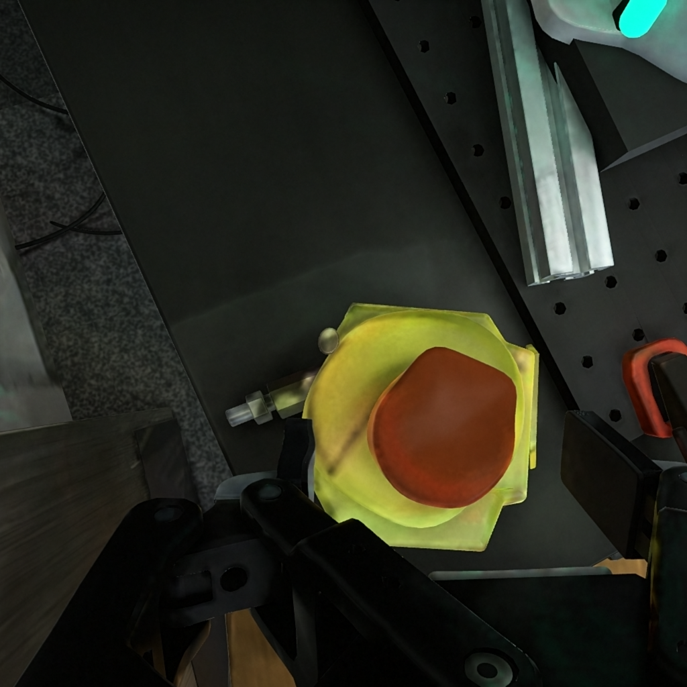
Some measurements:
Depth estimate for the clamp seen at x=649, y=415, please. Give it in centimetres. Roughly 24.7 centimetres.
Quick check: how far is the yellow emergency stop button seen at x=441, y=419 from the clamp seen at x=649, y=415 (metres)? My estimate is 0.130 metres.
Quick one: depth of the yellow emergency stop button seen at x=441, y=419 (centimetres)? Close to 16.3 centimetres.
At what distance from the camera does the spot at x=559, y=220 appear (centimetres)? Looks like 23.1 centimetres.
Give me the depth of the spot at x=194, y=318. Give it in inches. Roughly 10.2 inches.
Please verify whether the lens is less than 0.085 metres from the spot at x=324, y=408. No
